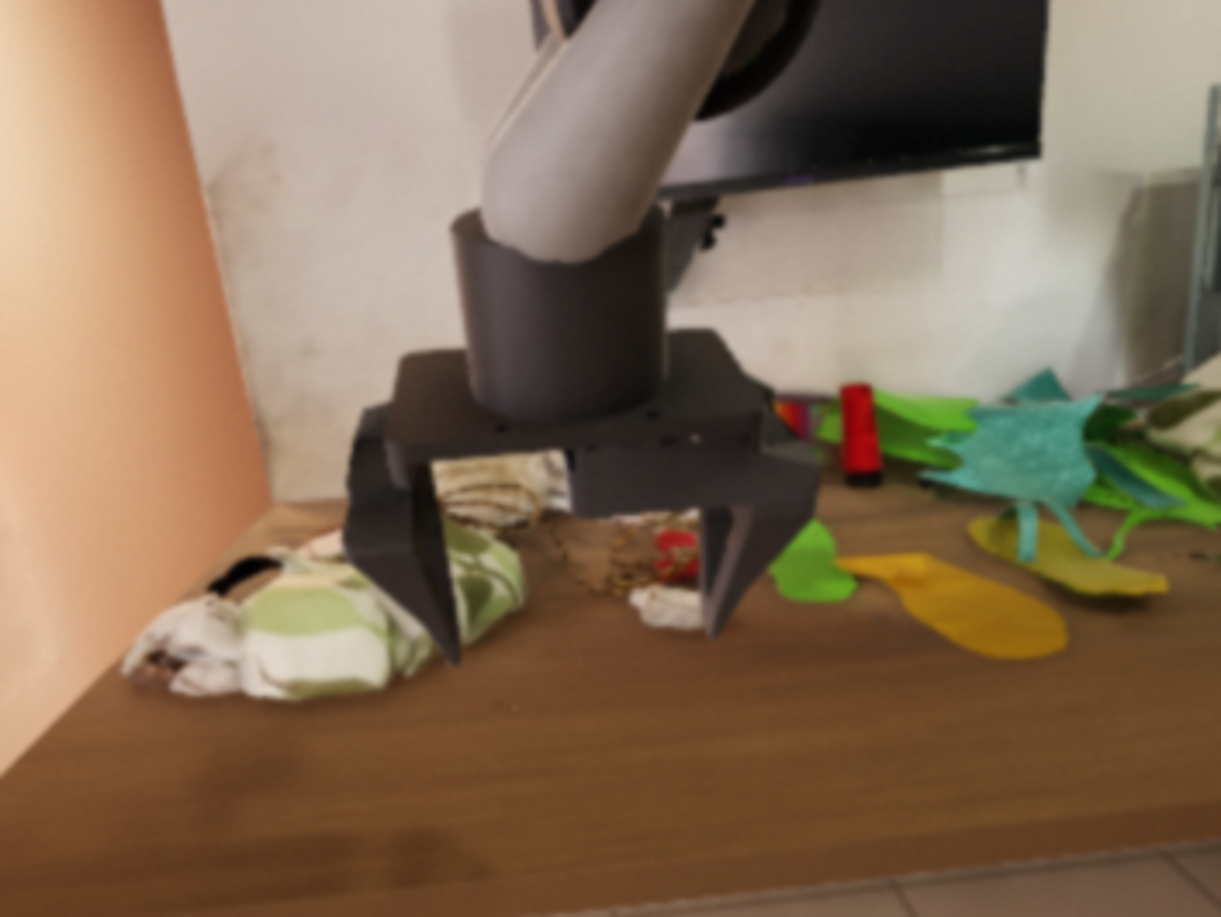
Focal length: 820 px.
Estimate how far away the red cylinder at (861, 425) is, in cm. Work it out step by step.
True size ≈ 11.9 cm
Edges: (861, 384), (861, 487)
Size in the image = 487 - 384 = 103 px
Distance = focal length * true size / size in the image = 820 * 11.9 / 103 = 94.7 cm
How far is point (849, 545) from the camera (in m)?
0.792
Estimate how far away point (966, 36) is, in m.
0.868
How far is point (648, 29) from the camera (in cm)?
15.8
